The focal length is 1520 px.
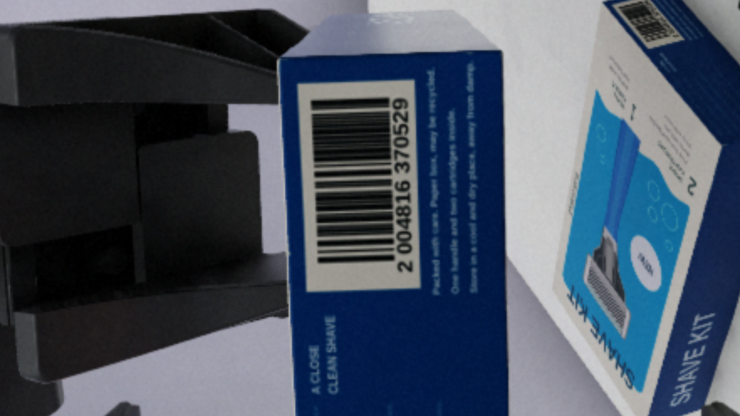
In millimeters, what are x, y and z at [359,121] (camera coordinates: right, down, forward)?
(-2, -13, 233)

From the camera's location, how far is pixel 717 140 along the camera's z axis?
0.61m

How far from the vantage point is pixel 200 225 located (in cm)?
47.5

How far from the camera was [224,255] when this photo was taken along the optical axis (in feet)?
1.59

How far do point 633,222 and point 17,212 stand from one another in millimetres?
352

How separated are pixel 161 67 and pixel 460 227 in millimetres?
204

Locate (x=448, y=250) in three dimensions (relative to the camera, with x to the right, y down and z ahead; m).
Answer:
(0.012, 0.007, 0.236)

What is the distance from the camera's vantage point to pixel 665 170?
0.66 m

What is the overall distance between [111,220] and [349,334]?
0.729 ft

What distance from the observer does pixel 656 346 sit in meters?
0.71

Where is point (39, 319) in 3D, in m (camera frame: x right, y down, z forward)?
(-0.091, 0.031, 0.416)

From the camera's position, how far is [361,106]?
23.3cm

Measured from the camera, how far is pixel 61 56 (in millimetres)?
411

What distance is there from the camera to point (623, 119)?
682 mm

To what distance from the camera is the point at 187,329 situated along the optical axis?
1.428 feet
